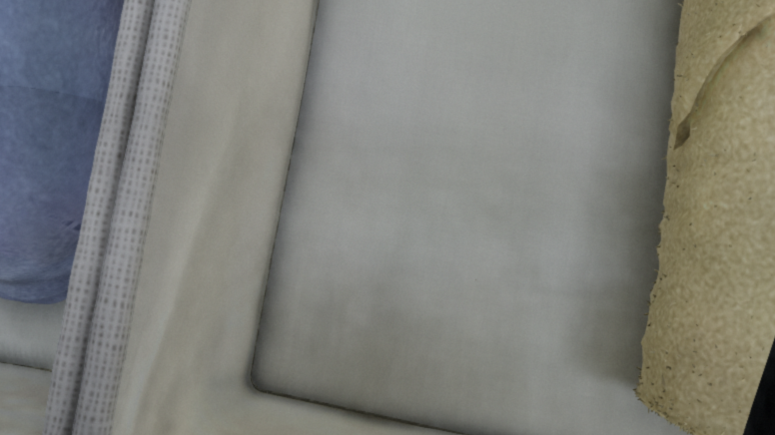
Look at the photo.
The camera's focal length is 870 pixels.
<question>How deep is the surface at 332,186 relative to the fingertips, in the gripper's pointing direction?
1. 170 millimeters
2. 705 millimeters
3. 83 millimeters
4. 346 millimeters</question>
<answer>1</answer>
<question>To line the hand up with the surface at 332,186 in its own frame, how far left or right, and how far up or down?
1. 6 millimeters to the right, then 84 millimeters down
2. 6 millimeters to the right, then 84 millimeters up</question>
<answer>1</answer>
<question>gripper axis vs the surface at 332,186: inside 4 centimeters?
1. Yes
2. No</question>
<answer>2</answer>
